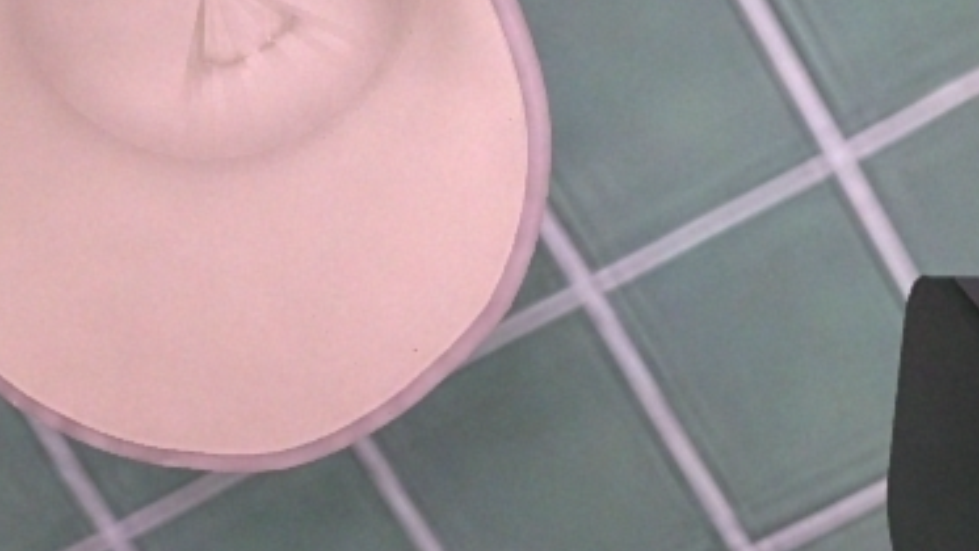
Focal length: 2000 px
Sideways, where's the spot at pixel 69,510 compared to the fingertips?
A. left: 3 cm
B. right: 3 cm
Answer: A. left: 3 cm
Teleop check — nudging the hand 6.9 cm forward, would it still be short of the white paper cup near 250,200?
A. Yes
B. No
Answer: A. Yes
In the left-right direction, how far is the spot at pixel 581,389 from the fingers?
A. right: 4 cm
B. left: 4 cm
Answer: A. right: 4 cm
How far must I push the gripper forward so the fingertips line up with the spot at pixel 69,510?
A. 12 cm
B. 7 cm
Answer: A. 12 cm
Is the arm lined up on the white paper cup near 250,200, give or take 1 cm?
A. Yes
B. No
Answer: B. No
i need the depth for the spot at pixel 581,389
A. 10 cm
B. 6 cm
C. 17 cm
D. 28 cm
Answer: D. 28 cm
